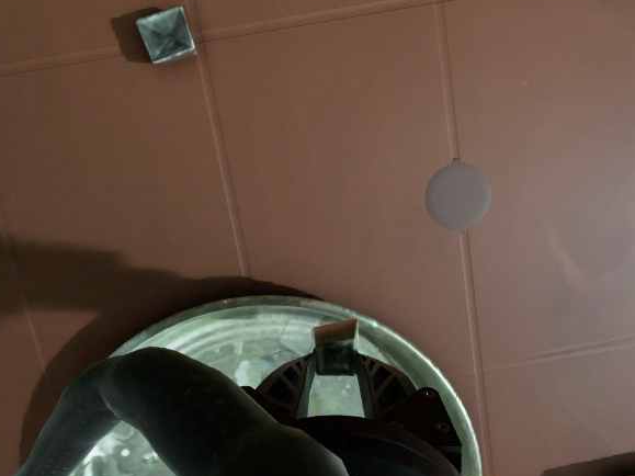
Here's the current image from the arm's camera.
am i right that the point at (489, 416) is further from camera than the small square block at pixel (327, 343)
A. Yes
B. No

A

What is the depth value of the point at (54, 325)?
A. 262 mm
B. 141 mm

A

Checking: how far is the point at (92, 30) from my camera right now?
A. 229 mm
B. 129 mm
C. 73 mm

A

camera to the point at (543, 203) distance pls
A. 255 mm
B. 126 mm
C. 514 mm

A

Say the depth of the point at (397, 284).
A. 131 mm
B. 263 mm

B

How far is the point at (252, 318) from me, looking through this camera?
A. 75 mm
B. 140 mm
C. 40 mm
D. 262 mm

D

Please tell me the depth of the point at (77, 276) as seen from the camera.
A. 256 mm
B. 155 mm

A

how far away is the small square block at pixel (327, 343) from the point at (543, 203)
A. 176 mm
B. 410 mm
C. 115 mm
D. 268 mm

A

